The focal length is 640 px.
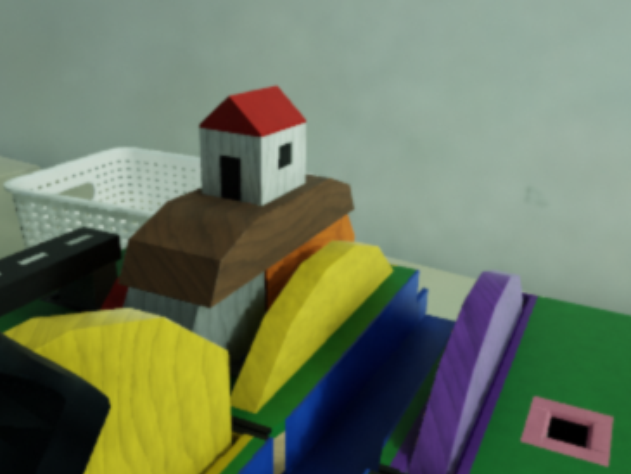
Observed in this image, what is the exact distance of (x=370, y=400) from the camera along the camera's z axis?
23.6 centimetres

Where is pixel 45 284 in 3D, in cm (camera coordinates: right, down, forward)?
(-8.9, 1.6, 22.6)

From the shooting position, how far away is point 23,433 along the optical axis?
10.5 centimetres

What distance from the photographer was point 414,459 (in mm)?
170

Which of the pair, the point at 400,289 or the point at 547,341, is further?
the point at 400,289

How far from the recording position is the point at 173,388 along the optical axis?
153 millimetres

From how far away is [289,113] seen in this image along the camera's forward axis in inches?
8.87

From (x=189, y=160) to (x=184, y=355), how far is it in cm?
47.9

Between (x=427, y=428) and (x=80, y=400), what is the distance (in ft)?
0.309

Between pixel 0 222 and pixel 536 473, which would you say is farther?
pixel 0 222

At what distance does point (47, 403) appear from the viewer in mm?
108

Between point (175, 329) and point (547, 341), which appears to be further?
point (547, 341)

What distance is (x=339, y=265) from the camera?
22.6cm

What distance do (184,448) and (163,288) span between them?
0.053 metres

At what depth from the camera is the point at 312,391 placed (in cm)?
20.0

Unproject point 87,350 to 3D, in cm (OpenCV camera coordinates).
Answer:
(-4.2, 2.1, 12.6)

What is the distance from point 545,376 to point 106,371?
14.1 cm
